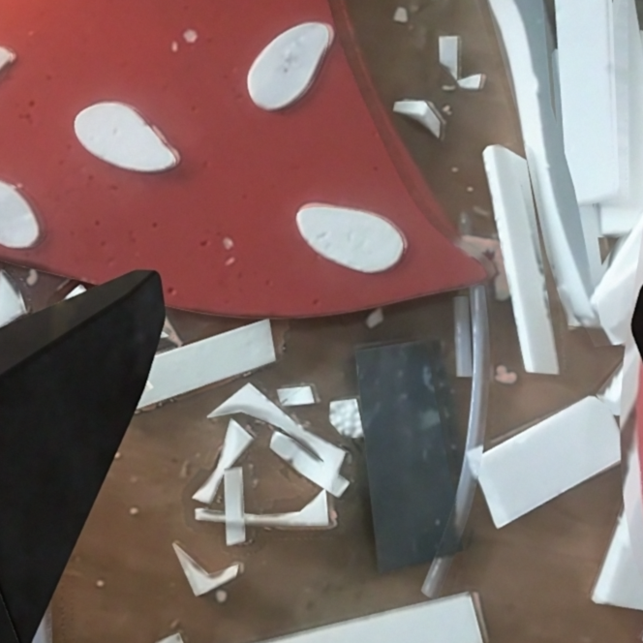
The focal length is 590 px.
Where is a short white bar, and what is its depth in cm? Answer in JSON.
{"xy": [197, 371], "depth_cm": 32.1}
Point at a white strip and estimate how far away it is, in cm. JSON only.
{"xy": [583, 75], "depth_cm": 35.2}
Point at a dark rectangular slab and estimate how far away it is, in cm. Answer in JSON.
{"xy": [413, 525], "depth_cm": 31.1}
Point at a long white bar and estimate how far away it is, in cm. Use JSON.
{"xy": [444, 622], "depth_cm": 30.6}
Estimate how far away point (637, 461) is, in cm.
26.4
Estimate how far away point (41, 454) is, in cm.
7.2
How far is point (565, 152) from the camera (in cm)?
35.3
